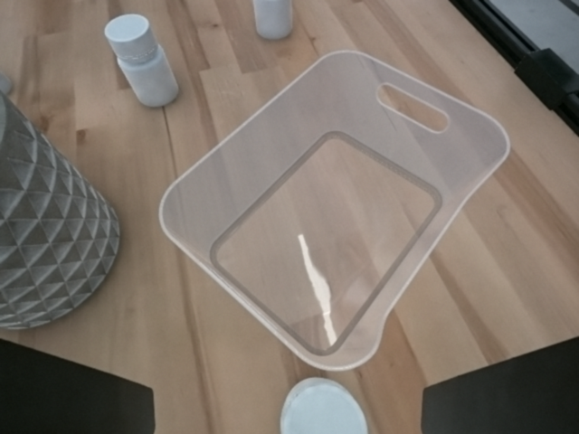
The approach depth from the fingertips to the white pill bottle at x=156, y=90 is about 0.25 m.
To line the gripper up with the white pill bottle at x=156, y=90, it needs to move 0.13 m left.
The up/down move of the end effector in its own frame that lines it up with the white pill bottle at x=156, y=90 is 0.14 m up.
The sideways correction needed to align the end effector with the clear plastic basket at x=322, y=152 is 0.03 m right.
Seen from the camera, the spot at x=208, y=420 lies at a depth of 0.20 m.
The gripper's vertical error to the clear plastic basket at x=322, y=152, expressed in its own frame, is 0.08 m up.
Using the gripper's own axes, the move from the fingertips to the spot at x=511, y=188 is 0.19 m right, 0.05 m up and 0.21 m forward.
